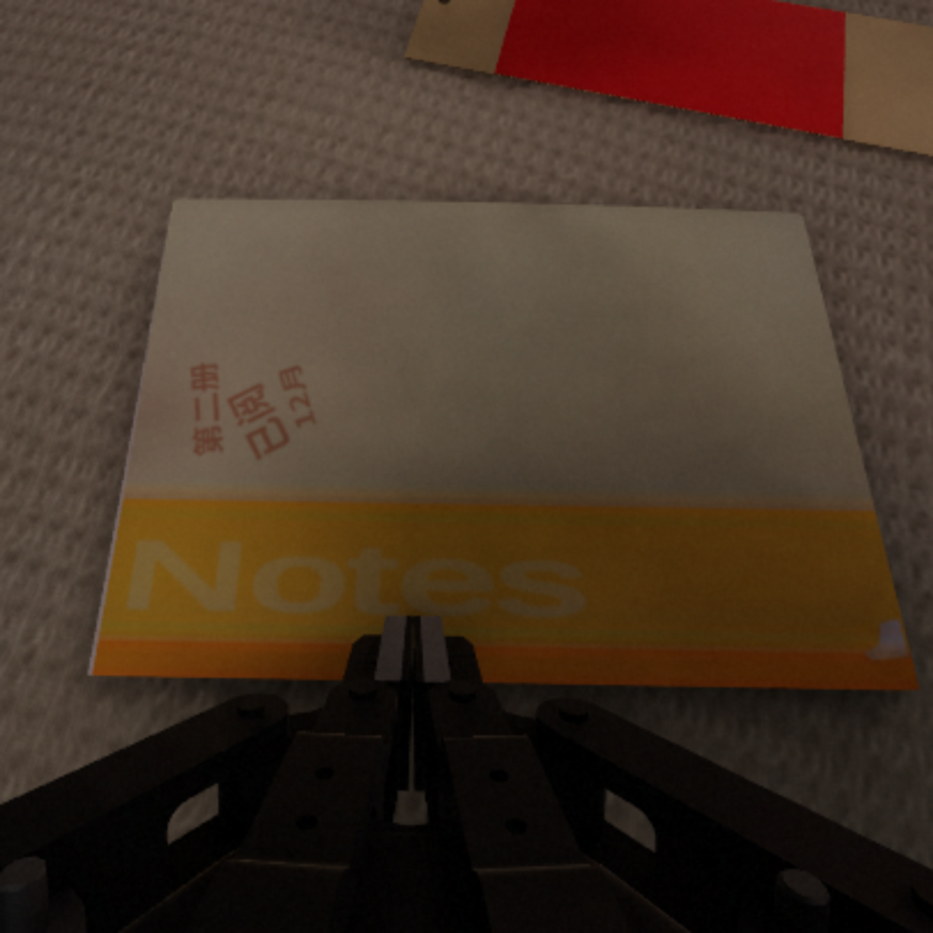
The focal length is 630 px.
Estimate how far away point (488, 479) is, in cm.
17.8
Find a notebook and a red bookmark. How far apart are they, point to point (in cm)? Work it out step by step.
Notebook: pixel (281, 423), depth: about 18.3 cm
Red bookmark: pixel (559, 5), depth: about 25.3 cm
Difference in the image plane: about 19.9 cm
Depth difference = 25.3 - 18.3 = 7.0 cm
Total distance = sqrt(difference in the image plane^2 + depth difference^2) = sqrt(19.9^2 + 7.0^2) = 21.1 cm
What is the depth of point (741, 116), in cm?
23.3
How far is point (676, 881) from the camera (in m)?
0.083
